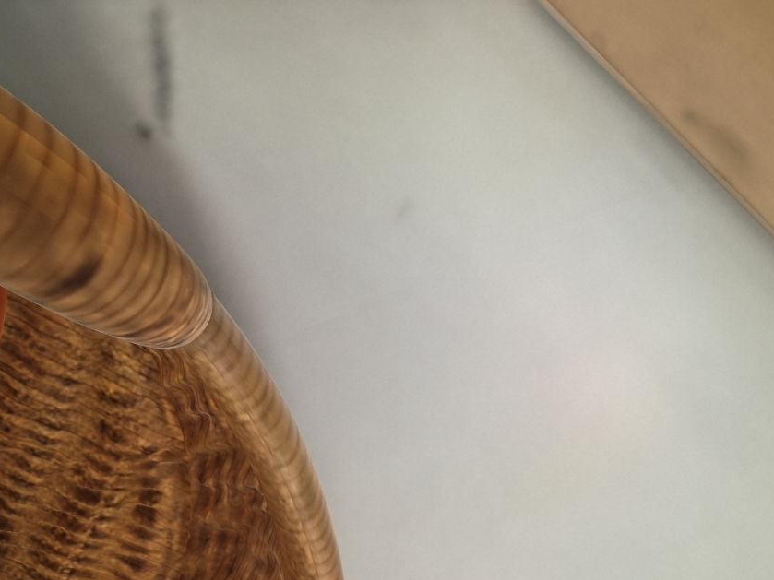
- The gripper needs to line up with pixel (696,304); what side-to-side move does that take (centimetres)? Roughly is fine.
- 8 cm right.
- What's the forward offset of pixel (458,384) from the fingertips along the tool axis (centimetres)? Roughly is fine.
- 13 cm.
- Pixel (458,384), left of the hand or right of it?
- Right.
- Pixel (359,240) sits on which side of the fingers, left or right?
- Left.
- tcp to pixel (696,304) along the approach axis, how far
In centimetres, please. Roughly is fine.
- 14 cm.
- How much farther forward along the gripper's axis is pixel (359,240) than the fingertips (centimetres)? Roughly is fine.
- 13 cm.
